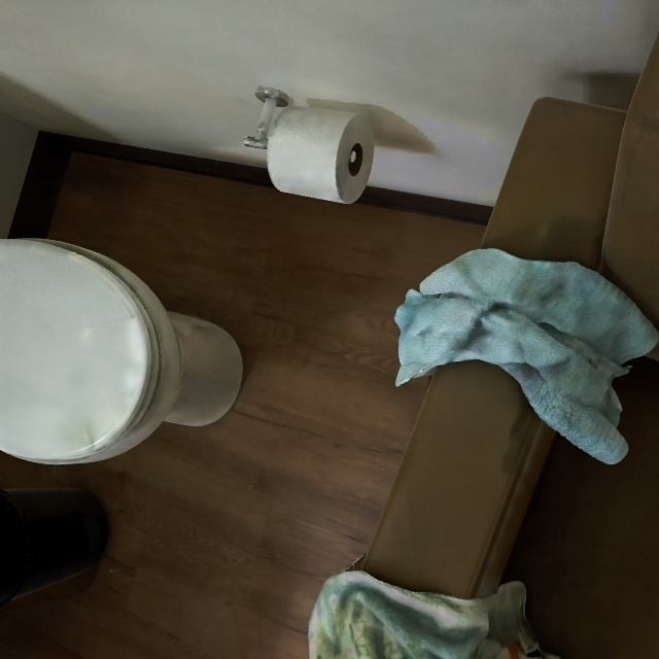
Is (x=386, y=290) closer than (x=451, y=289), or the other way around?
(x=451, y=289)

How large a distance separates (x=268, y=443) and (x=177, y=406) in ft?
0.713

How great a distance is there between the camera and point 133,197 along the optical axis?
168.8 centimetres

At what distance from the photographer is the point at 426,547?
60.5cm

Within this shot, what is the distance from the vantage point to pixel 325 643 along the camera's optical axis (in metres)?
0.628

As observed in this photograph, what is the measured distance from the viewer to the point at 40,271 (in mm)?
1153

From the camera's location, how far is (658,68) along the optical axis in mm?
441

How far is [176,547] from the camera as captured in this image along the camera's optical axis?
151.3cm

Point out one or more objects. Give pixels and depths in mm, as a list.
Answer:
- toilet paper roll [313, 157]: 887 mm
- light blue cloth [574, 365]: 552 mm

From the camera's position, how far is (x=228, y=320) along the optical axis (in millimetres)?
1539

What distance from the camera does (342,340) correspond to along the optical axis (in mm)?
1428

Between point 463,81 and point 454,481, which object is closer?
point 454,481

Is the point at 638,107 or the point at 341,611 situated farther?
the point at 341,611

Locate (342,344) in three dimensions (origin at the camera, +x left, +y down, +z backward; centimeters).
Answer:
(-2.7, 3.1, -142.7)

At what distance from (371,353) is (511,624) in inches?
29.21

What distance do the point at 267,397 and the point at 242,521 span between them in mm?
268

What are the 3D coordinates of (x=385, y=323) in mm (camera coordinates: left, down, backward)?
(-115, -12, -1397)

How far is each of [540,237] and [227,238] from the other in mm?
1060
